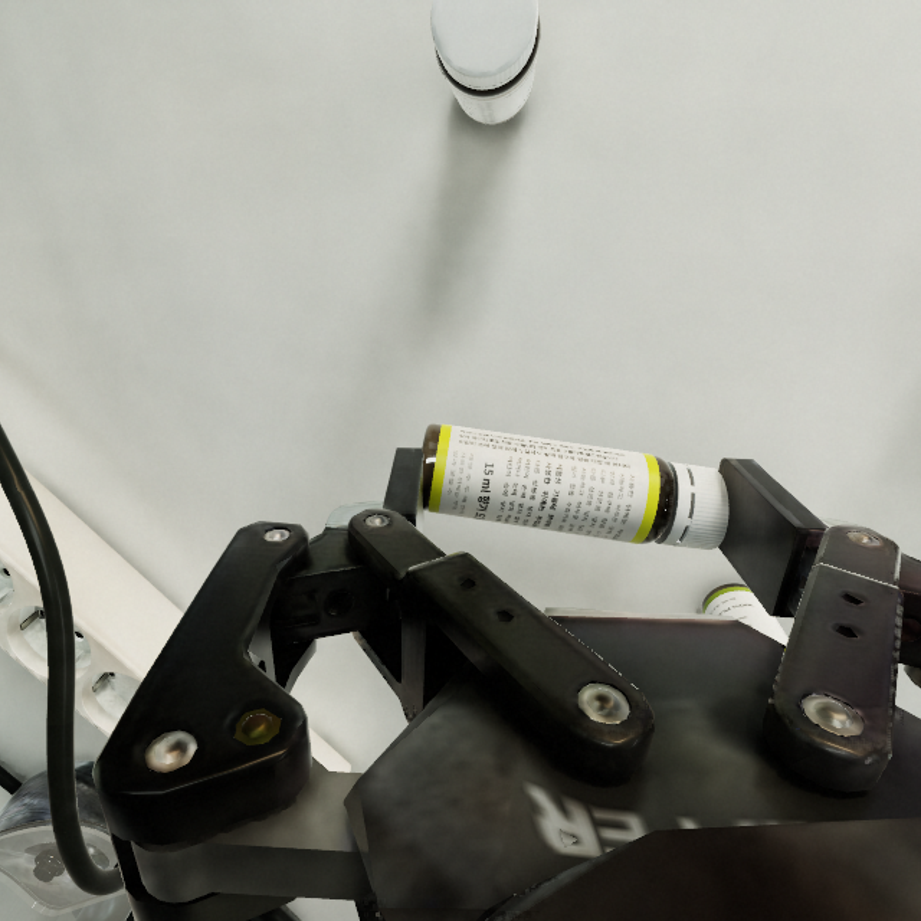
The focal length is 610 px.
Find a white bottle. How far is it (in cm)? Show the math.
Pixel: (459, 468)
Edge pixels: (540, 529), (553, 440)
Size in pixels = sqrt((553 - 540)^2 + (529 - 440)^2) = 90 px
Physical size ≈ 2.3 cm
Depth = focal length * physical size / size in pixels = 610 * 2.3 / 90 = 15.6 cm
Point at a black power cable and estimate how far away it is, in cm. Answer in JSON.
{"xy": [65, 701], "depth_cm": 18.4}
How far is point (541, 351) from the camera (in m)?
0.222
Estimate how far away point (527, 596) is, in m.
0.264
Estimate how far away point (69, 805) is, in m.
0.189
